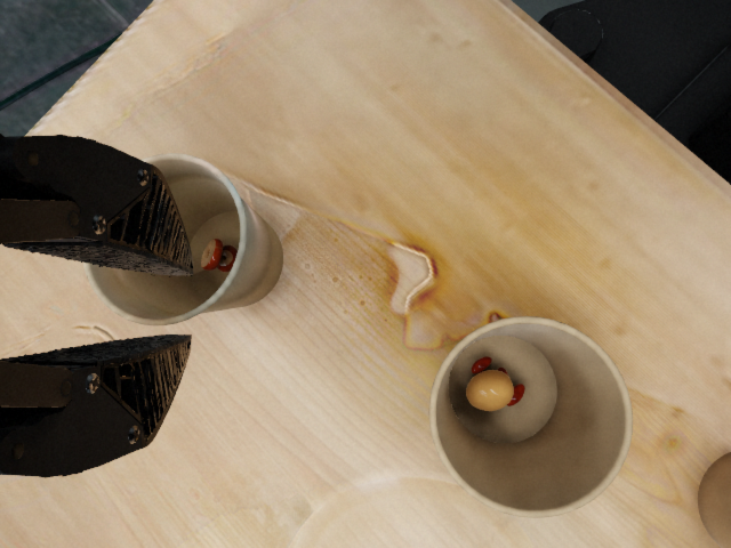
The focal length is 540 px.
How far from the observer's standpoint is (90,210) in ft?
0.407

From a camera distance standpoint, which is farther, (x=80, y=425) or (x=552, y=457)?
(x=552, y=457)

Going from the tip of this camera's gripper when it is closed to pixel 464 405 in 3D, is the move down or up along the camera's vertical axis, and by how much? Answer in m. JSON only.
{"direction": "down", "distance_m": 0.055}

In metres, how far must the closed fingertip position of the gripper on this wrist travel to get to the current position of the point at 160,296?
0.065

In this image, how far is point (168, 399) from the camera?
165 millimetres

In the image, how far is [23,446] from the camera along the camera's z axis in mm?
103

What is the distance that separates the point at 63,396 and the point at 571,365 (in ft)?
0.641

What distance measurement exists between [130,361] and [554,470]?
0.555ft

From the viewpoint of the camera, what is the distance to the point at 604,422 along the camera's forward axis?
8.13 inches

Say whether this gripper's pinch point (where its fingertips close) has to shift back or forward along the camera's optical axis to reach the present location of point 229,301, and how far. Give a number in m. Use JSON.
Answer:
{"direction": "forward", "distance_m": 0.045}

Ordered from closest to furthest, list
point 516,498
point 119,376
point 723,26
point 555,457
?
point 119,376, point 516,498, point 555,457, point 723,26

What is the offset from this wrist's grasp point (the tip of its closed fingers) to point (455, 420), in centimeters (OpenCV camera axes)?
(11.2, 5.9, 6.1)

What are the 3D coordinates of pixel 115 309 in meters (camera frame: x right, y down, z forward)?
(-0.101, 0.015, 0.217)

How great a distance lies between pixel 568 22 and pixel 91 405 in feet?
1.861

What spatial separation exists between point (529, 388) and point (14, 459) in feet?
0.734

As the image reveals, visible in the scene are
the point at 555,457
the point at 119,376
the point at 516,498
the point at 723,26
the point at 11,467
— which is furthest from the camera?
the point at 723,26

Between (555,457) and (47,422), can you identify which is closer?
(47,422)

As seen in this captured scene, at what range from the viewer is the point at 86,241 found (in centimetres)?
12.9

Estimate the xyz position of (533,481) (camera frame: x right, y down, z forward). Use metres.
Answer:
(0.068, 0.084, 0.216)

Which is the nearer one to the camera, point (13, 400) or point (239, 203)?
point (13, 400)

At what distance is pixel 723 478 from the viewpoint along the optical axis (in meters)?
0.242

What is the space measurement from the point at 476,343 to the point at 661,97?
1.476ft

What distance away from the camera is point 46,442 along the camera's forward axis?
110 mm

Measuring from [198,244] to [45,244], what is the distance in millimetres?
167

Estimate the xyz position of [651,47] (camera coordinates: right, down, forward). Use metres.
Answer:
(0.306, -0.242, 0.574)

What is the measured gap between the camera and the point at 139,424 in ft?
0.476

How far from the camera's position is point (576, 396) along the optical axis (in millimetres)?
239
